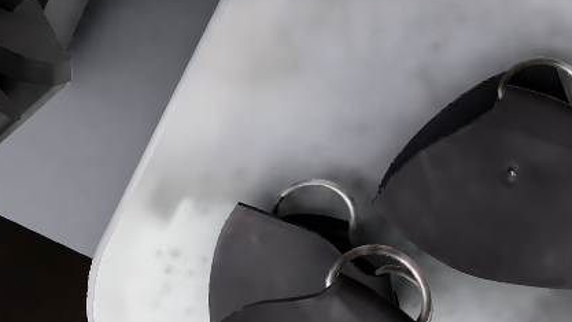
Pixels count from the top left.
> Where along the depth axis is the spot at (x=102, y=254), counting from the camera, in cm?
24.3 centimetres
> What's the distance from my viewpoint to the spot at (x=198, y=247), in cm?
24.2 centimetres
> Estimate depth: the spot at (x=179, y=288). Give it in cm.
24.6 centimetres
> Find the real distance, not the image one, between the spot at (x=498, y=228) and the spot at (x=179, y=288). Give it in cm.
9.4 centimetres
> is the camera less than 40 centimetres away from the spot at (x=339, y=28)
yes
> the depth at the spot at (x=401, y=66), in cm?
22.6 centimetres
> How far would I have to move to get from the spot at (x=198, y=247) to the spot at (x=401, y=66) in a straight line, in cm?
7.8 centimetres
